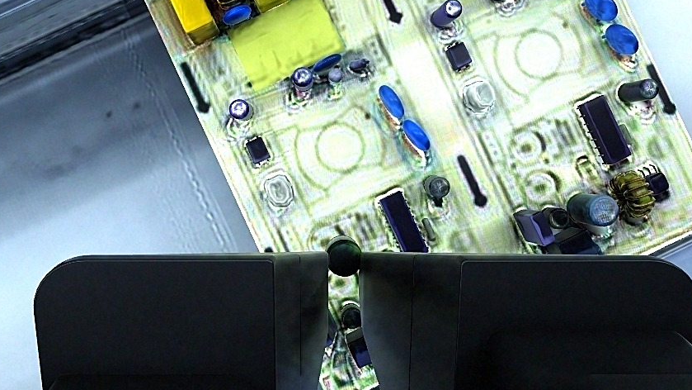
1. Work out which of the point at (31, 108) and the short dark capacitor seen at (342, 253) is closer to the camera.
short dark capacitor seen at (342, 253)
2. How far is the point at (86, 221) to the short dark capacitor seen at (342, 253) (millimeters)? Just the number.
134
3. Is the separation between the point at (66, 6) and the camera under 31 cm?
Yes.
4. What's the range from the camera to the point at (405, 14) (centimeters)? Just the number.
18.7
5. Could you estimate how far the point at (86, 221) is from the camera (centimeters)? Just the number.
23.8
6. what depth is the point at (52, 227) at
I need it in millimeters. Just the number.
237
